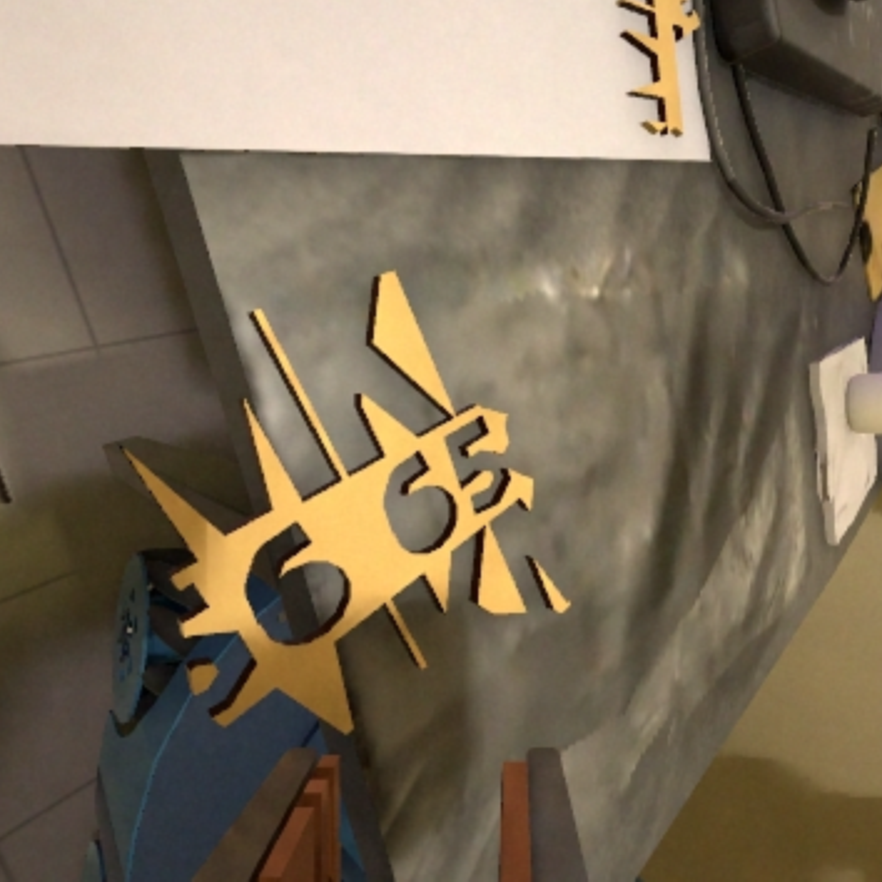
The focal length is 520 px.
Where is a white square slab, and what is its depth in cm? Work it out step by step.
Pixel: (838, 459)
Endpoints: (837, 346), (851, 523)
Apparent size = sqrt((851 - 837)^2 + (523 - 346)^2) = 178 px
True size: about 11.0 cm
Depth = focal length * true size / apparent size = 520 * 11.0 / 178 = 32.1 cm
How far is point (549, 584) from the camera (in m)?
0.130
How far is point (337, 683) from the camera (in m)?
0.091
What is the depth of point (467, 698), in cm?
11.6
